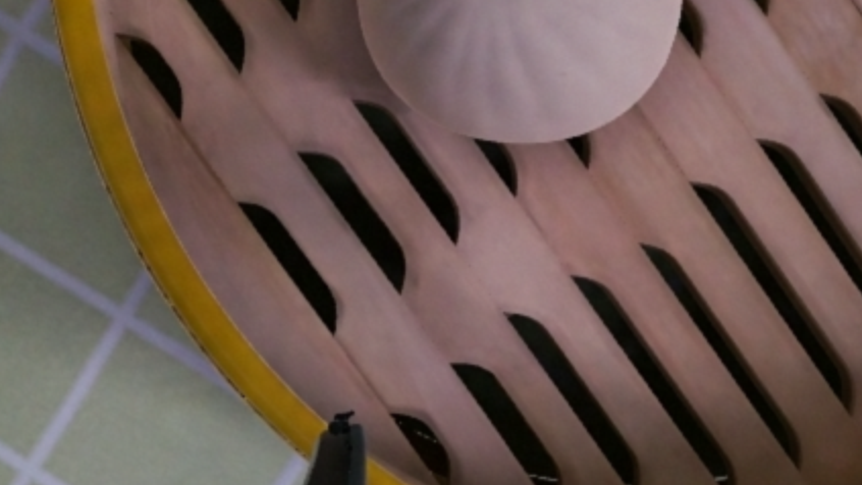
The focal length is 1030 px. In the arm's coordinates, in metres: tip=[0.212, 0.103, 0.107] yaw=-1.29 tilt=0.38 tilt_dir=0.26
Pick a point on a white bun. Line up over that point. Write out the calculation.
White bun: pixel (545, 45)
Going straight down, the gripper lands at: (544, 396)
Error right in the image: about -0.007 m
Error up in the image: about 0.056 m
Image right, in the arm's axes = (cos(yaw), sin(yaw)) = (cos(-1.29), sin(-1.29)) = (0.277, -0.961)
Image up, in the arm's axes = (-sin(yaw), cos(yaw)) = (0.961, 0.277)
Move = error right * image right + error up * image up = -0.007 * (0.277, -0.961) + 0.056 * (0.961, 0.277) = (0.052, 0.022) m
Goal = tip + move = (0.212, 0.103) + (0.052, 0.022) = (0.264, 0.125) m
Distance to move = sqrt(0.052^2 + 0.022^2) = 0.056 m
Already lined up (within 0.02 m)? 0.056 >= 0.02, so no
